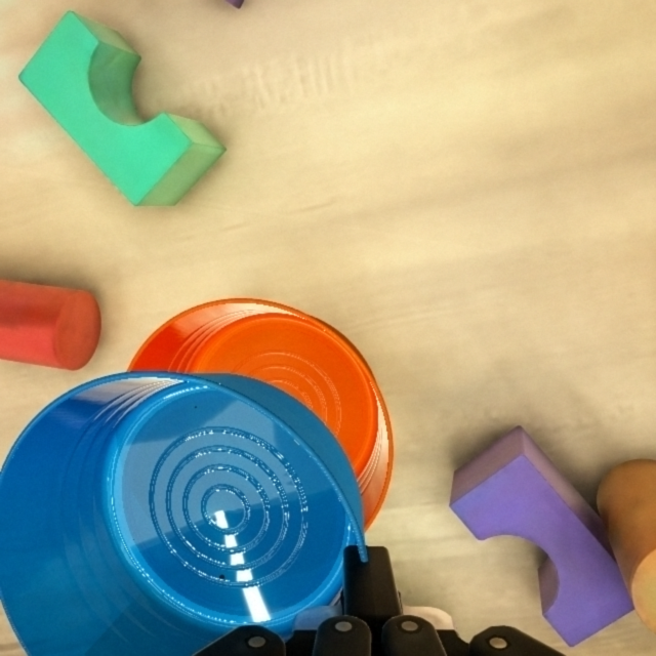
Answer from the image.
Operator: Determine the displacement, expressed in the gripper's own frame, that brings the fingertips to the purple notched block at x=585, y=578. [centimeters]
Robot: 9.1 cm right, 4.1 cm down, 7.4 cm forward
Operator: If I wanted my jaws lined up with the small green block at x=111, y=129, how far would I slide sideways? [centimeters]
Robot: 10.0 cm left
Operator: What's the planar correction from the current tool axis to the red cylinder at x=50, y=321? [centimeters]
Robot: 13.4 cm left, 5.3 cm up
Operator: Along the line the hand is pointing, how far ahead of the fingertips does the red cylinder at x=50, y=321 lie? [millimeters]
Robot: 127 mm
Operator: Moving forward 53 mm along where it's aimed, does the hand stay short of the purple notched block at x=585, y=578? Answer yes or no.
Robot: yes
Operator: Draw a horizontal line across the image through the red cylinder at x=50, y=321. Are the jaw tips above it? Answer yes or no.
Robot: no
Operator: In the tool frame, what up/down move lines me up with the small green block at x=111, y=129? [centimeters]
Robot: 13.5 cm up
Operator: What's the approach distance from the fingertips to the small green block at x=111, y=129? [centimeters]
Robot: 11.8 cm
